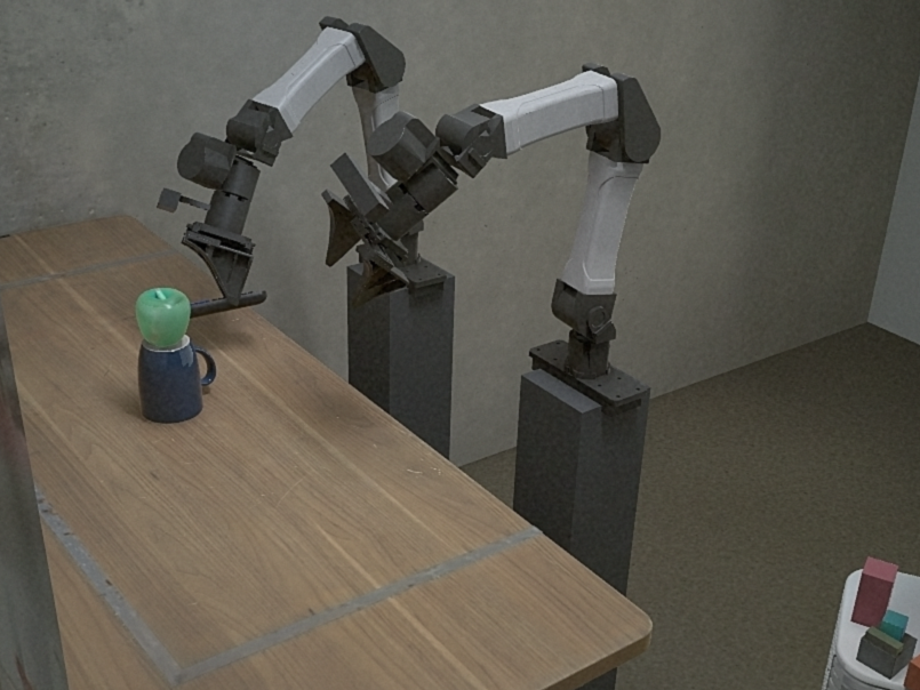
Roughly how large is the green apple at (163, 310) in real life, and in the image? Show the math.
Physical size ≈ 7.9 cm
Endpoints: (163, 287), (163, 346)
Apparent size = 346 - 287 = 59 px
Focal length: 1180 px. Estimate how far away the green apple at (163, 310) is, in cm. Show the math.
Distance from the camera = focal length × physical size / apparent size = 1180 × 7.9 / 59 = 158.0 cm
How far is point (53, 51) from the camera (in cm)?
208.8
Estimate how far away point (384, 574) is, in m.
1.339
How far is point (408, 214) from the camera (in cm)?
146.2
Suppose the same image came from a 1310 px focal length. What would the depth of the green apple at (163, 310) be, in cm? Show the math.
Distance from the camera = focal length × physical size / apparent size = 1310 × 7.9 / 59 = 175.4 cm
